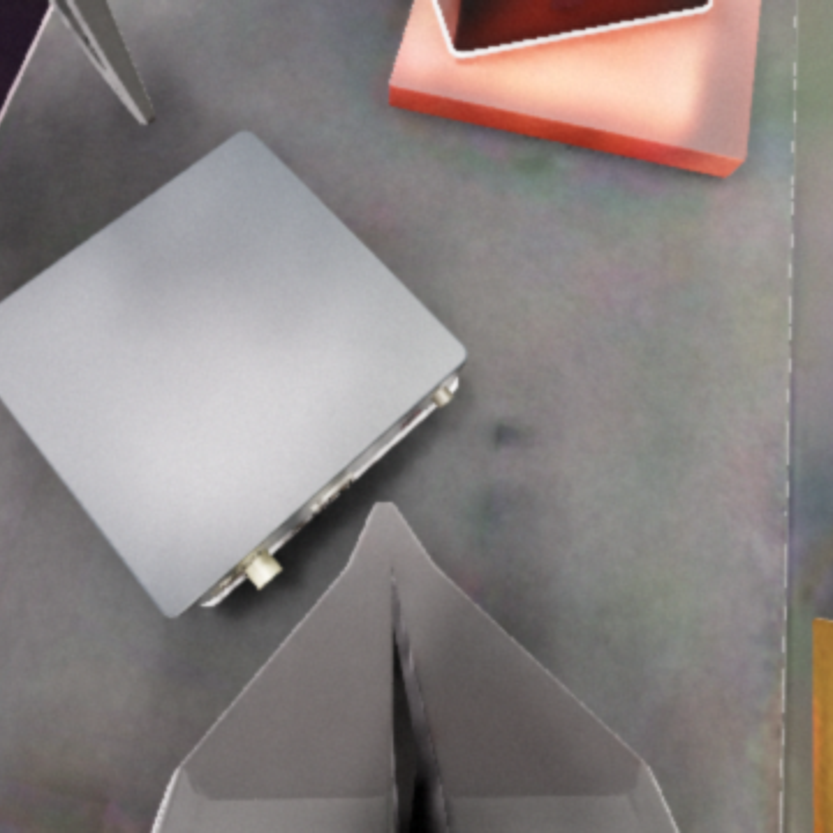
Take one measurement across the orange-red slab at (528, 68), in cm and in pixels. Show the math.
Real size ≈ 13.3 cm
Opposite edges: (398, 57), (751, 89)
Size in pixels = √((751 - 398)² + (89 - 57)²) = 354 px
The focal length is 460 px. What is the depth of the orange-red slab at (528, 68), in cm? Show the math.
Distance = focal length × real size / size in pixels = 460 × 13.3 / 354 = 17.3 cm
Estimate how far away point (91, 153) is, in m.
0.18
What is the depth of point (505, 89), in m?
0.17
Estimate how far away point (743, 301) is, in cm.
16.7
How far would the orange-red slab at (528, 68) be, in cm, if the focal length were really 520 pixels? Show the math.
Distance = focal length × real size / size in pixels = 520 × 13.3 / 354 = 19.5 cm
